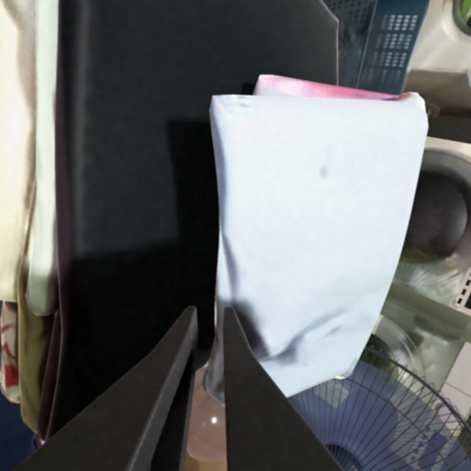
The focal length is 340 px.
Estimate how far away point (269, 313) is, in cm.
13.3
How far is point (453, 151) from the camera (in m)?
1.344
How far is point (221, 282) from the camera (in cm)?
12.5
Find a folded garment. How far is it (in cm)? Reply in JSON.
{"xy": [318, 294], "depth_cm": 13.7}
